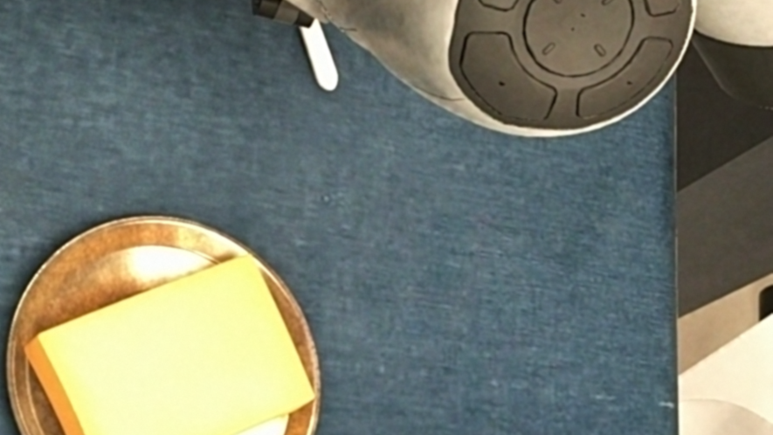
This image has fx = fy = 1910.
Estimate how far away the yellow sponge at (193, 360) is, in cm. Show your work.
Real size: about 10.4 cm
Edge pixels: (58, 418), (283, 322)
Size in pixels = sqrt((283 - 58)^2 + (418 - 322)^2) = 245 px
Distance from the camera = focal length * real size / size in pixels = 1910 * 10.4 / 245 = 81.1 cm
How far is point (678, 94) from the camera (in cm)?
125.2
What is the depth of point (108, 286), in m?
0.81
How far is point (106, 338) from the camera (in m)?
0.78
